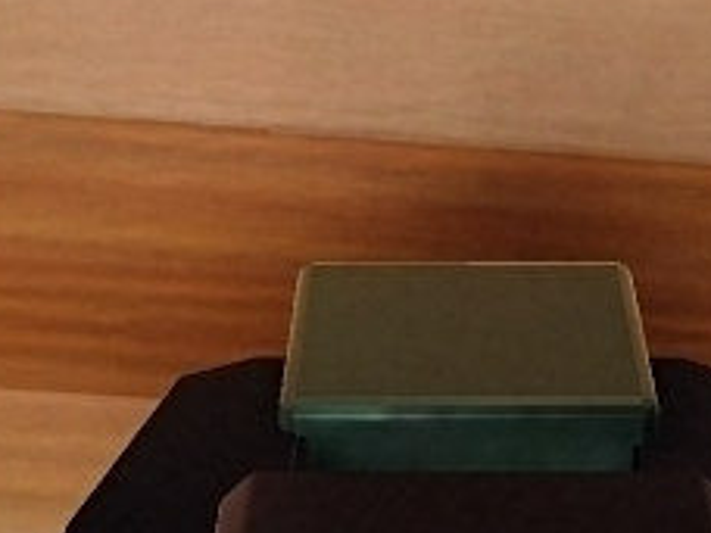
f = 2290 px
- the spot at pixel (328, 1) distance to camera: 0.220 m
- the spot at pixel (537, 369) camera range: 0.185 m
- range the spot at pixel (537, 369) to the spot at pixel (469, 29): 0.048 m
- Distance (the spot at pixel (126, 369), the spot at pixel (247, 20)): 0.040 m
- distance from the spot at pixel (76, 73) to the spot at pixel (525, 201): 0.046 m
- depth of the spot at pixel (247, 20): 0.221 m
